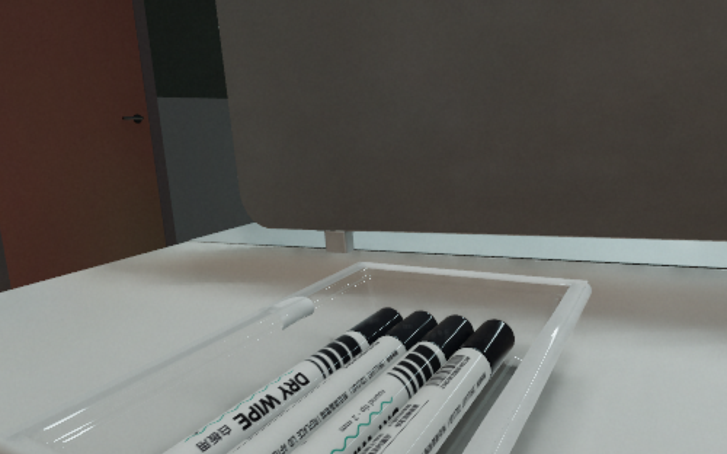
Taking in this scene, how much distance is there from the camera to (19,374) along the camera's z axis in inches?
9.57

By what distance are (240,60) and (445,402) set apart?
14.82 inches

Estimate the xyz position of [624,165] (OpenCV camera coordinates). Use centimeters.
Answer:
(15.7, -3.7, 31.8)

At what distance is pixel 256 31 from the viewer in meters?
0.436

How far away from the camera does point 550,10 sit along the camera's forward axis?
32.1 cm

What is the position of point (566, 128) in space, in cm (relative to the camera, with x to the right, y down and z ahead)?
(12.7, -6.2, 33.0)

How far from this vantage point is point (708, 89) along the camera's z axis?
28.9 cm

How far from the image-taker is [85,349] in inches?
10.53

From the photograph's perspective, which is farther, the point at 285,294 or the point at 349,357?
the point at 285,294

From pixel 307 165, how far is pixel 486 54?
0.169 metres

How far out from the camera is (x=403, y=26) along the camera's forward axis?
371 millimetres

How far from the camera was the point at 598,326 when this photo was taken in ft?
0.804

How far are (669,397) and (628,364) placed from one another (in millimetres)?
26

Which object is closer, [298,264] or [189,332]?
[189,332]

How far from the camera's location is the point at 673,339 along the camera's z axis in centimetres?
22.5

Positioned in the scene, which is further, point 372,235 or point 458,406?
point 372,235

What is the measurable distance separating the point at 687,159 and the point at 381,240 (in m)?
0.245

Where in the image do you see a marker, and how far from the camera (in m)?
(409,432), 0.141 m
